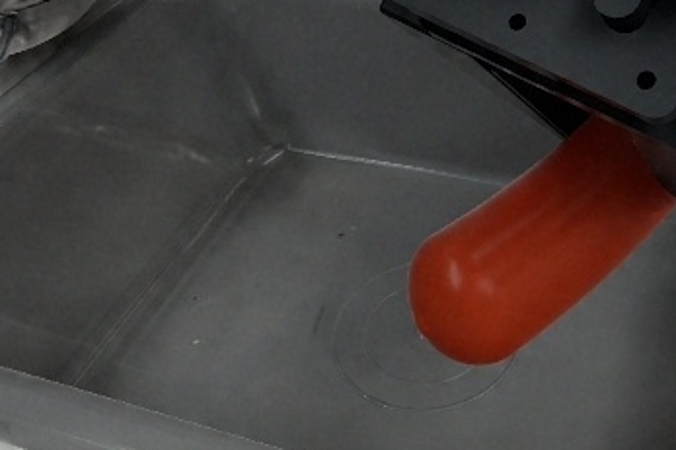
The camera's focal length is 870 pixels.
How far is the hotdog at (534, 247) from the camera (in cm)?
16.5
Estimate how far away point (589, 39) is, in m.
0.115
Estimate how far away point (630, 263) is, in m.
0.278
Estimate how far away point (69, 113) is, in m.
0.265
